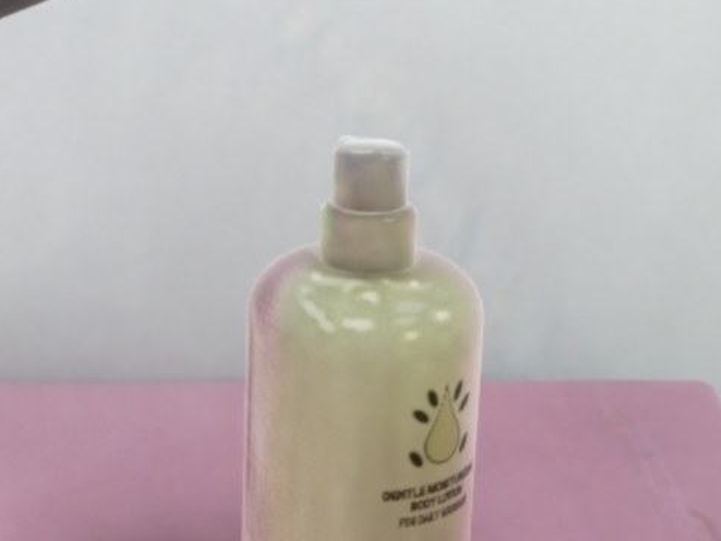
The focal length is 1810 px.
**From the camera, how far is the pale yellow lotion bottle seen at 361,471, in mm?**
593

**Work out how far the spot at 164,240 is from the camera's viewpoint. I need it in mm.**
849

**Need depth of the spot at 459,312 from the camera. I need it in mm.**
595

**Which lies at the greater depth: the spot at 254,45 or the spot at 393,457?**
spot at 254,45

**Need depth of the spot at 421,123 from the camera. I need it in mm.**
838

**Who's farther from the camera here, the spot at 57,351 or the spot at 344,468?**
spot at 57,351

